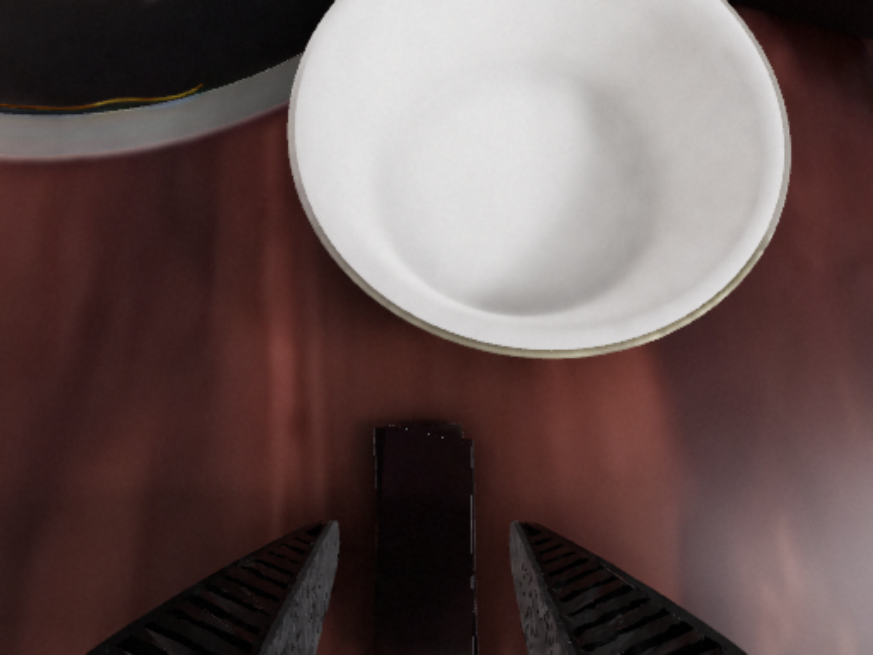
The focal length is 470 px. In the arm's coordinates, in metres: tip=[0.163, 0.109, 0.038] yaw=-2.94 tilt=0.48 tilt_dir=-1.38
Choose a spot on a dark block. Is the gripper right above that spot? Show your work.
Dark block: pixel (379, 456)
Going straight down, the gripper lands at: (425, 525)
Gap right in the image ≈ -0.012 m
Gap up in the image ≈ 0.016 m
Image right, in the arm's axes = (cos(yaw), sin(yaw)) = (cos(-2.94), sin(-2.94)) = (-0.980, -0.200)
Image up, in the arm's axes = (-sin(yaw), cos(yaw)) = (0.200, -0.980)
Move = gap right × image right + gap up × image up = -0.012 × (-0.980, -0.200) + 0.016 × (0.200, -0.980) = (0.015, -0.013) m
Goal = tip + move = (0.163, 0.109) + (0.015, -0.013) = (0.178, 0.096) m
Length of the move = √(0.015² + (-0.013)²) = 0.01985 m
Lined up (within 0.02 m)? 0.01985 < 0.02, so yes
